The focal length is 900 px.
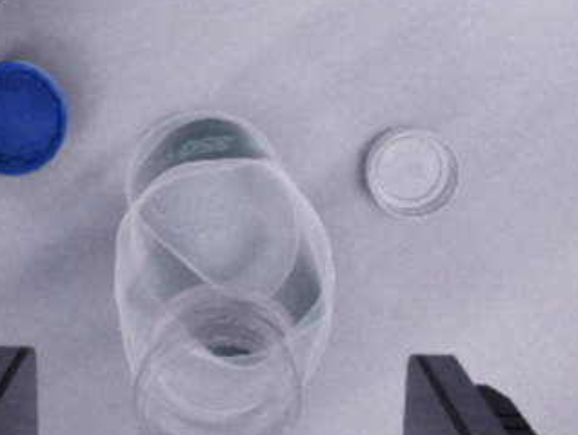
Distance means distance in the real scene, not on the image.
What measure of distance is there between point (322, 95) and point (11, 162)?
115 mm

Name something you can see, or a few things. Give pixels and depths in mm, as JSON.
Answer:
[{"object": "white bottle cap", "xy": [404, 159], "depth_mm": 328}, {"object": "small clear bottle", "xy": [220, 384], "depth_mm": 220}]

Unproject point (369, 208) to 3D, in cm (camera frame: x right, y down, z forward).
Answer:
(2.9, -0.4, 33.3)

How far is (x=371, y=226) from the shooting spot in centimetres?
33.5

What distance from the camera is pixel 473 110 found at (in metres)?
0.327

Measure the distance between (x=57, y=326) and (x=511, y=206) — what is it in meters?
0.175

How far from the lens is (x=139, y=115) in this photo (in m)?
0.319

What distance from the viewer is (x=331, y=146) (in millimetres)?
327

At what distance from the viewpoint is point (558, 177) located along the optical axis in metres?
0.336

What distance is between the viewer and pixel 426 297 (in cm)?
34.3

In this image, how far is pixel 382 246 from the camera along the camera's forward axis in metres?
0.337

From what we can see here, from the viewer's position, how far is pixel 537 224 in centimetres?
33.9

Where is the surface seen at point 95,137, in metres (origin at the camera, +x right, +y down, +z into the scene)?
(-0.070, -0.029, 0.320)
